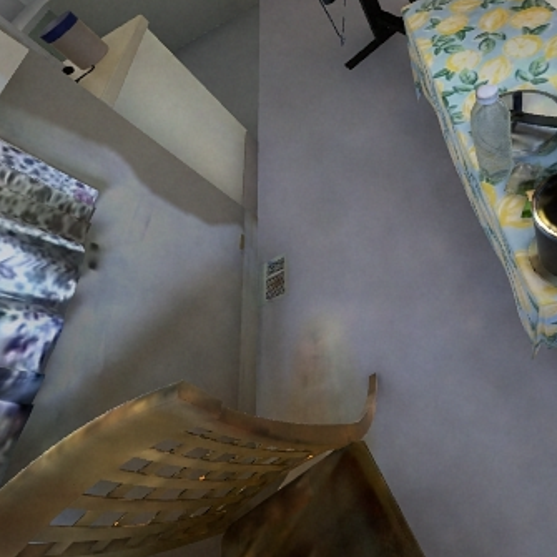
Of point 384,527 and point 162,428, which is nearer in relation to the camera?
point 162,428

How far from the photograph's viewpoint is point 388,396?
128.0 cm

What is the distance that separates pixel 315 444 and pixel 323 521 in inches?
7.55

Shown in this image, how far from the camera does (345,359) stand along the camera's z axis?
140.9cm

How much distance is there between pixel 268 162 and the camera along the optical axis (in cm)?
204.5

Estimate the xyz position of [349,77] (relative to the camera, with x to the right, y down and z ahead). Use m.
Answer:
(0.465, -1.301, 1.894)

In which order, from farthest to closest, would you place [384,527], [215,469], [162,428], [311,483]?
[311,483], [384,527], [215,469], [162,428]

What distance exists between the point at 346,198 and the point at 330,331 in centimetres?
61.9

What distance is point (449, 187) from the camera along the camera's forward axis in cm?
132.2

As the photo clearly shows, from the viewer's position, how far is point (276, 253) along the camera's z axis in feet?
5.81

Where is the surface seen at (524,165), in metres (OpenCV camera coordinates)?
(0.424, -0.192, 0.483)

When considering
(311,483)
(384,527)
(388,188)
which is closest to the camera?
(384,527)

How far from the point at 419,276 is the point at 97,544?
1073mm

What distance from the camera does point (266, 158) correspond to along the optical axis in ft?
6.78

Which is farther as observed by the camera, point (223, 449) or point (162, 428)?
point (223, 449)

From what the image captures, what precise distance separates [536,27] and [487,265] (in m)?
0.83

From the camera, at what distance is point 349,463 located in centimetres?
85.2

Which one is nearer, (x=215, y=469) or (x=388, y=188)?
(x=215, y=469)

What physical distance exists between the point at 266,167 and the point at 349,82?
2.473 feet

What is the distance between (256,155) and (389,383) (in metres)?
1.49

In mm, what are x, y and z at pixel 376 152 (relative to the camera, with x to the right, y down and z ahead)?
(521, -667, 1602)

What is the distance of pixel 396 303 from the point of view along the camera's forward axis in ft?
4.40

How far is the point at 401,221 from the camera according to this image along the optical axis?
4.647 ft
